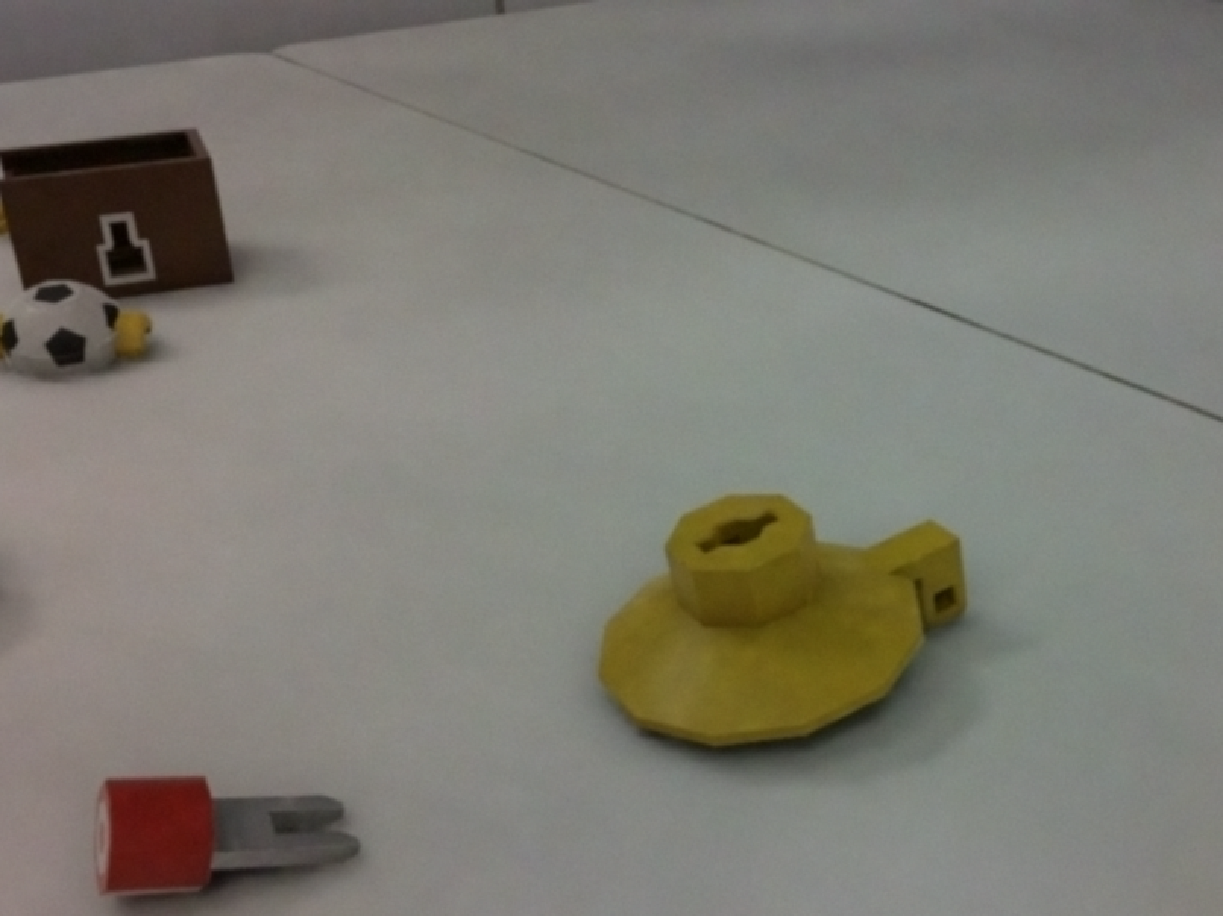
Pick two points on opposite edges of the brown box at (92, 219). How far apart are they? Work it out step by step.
Real size ≈ 7.8 cm
Opposite edges: (7, 229), (219, 206)
Size in the image = √((219 - 7)² + (229 - 206)²) = 213 px
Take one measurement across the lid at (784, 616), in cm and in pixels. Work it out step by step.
Real size ≈ 5.1 cm
Opposite edges: (764, 739), (802, 509)
Size in the image = √((802 - 764)² + (739 - 509)²) = 233 px
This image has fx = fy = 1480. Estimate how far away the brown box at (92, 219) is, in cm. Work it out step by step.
Distance = focal length · real size / size in the image = 1480 · 7.8 / 213 = 54.2 cm
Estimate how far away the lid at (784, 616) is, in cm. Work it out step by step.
Distance = focal length · real size / size in the image = 1480 · 5.1 / 233 = 32.4 cm
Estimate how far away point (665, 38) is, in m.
1.05
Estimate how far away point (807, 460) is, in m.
0.44
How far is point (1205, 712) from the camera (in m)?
0.32
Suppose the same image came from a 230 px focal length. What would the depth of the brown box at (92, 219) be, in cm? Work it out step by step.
Distance = focal length · real size / size in the image = 230 · 7.8 / 213 = 8.4 cm
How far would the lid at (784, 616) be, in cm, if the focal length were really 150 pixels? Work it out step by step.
Distance = focal length · real size / size in the image = 150 · 5.1 / 233 = 3.3 cm
